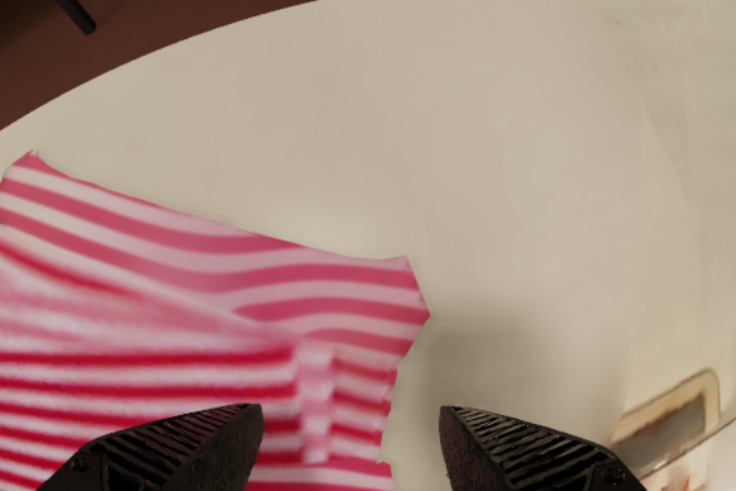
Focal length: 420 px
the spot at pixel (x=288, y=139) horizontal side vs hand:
left
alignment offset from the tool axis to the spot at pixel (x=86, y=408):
11.3 cm left, 1.8 cm down
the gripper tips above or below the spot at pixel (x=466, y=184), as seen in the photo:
below
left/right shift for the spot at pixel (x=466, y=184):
4.2 cm right
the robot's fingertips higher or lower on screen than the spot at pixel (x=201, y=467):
higher
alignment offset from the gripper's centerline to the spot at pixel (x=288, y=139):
2.6 cm left, 8.8 cm up
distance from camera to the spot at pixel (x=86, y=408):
13.9 cm
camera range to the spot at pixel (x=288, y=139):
15.6 cm
